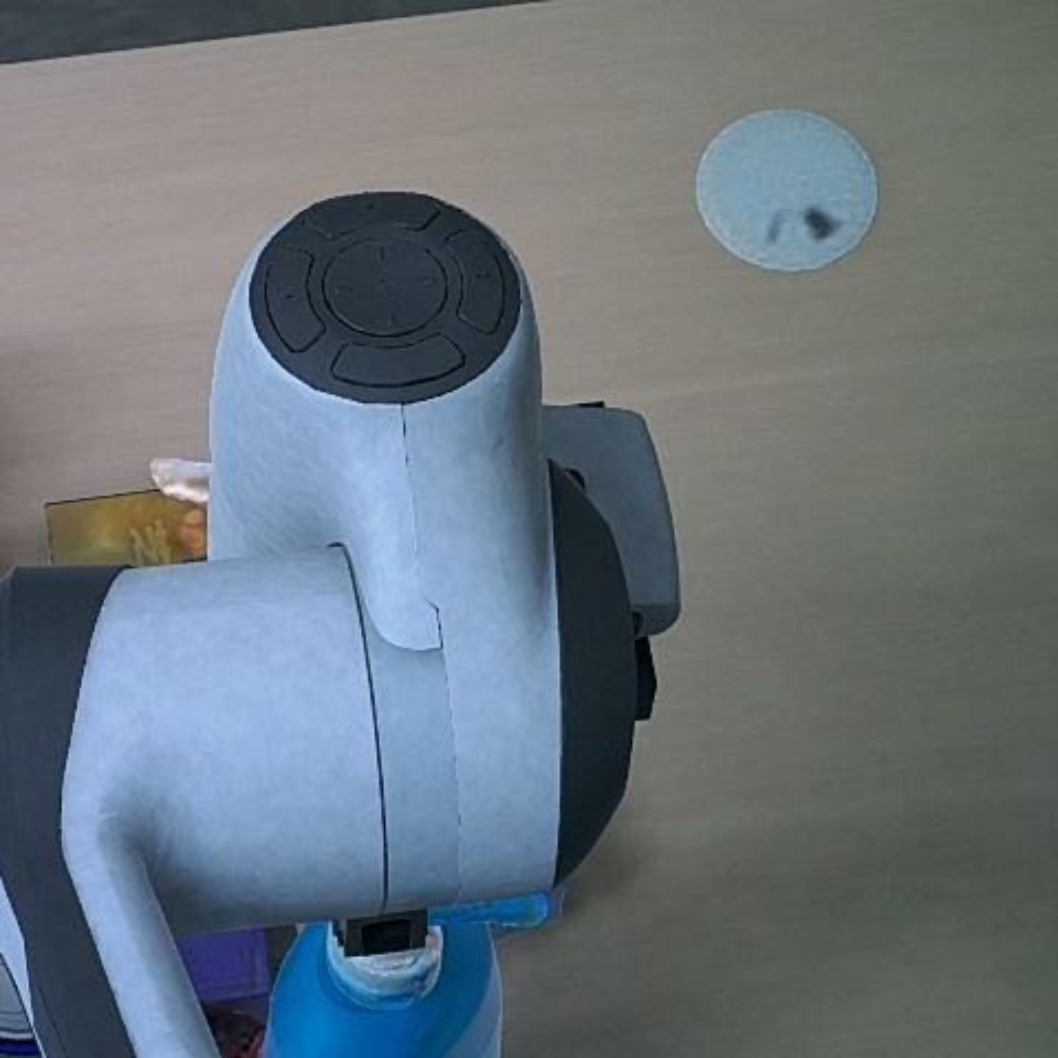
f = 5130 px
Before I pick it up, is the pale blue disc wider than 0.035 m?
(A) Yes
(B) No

A

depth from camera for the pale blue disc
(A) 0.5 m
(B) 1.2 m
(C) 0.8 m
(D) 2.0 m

D

